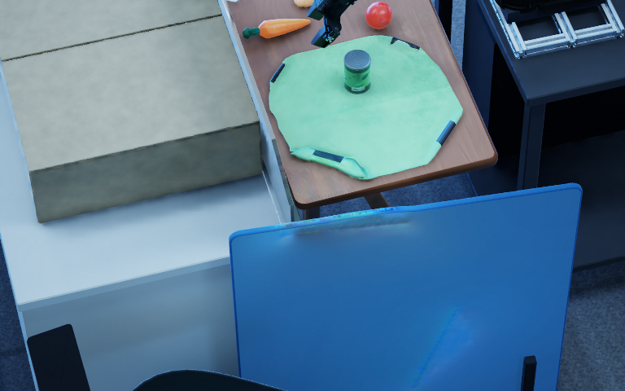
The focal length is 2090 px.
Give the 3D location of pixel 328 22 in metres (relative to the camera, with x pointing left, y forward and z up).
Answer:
(-0.026, 3.363, 0.279)

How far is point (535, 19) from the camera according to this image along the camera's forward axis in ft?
11.789

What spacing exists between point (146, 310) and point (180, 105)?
344 mm

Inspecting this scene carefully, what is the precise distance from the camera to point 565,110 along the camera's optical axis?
4014 millimetres

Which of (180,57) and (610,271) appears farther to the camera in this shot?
(610,271)

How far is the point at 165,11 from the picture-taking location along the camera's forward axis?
353.8 cm

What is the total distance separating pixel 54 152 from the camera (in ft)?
10.960

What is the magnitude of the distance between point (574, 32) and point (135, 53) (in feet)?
2.440

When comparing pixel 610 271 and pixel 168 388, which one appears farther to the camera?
pixel 610 271

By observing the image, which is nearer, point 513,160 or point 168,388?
point 168,388

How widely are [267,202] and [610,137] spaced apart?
94.3cm

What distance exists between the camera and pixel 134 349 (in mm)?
3511

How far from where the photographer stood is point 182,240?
11.143ft

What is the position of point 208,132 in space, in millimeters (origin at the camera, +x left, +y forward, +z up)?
(167, 3364, 102)

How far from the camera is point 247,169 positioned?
3460 mm

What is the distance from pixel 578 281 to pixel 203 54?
3.283 ft
